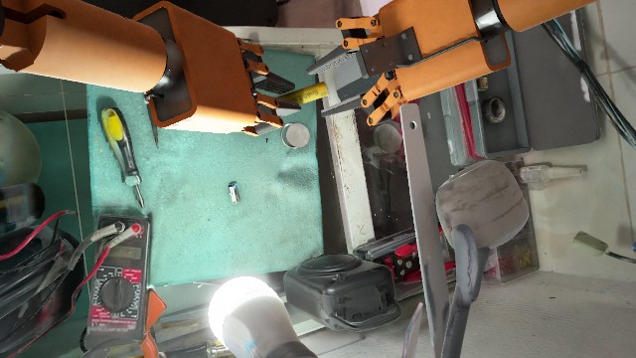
The 3D distance between the white lamp bulb at pixel (257, 315) and the yellow solder tube at pixel (308, 96) comes to 10.5 inches.
The image puts the yellow solder tube at pixel (308, 96) at a depth of 19.4 inches.
From the viewpoint of this photo, the white lamp bulb at pixel (257, 315) is 12.2 inches away.
Along the camera's viewing axis, point (28, 234) is 23.1 inches out.
Seen from the camera, of point (540, 113) and point (305, 92) the further one is point (540, 113).
In this photo, of the black portable speaker at pixel (347, 281) and point (474, 275), the one closer to the camera is point (474, 275).
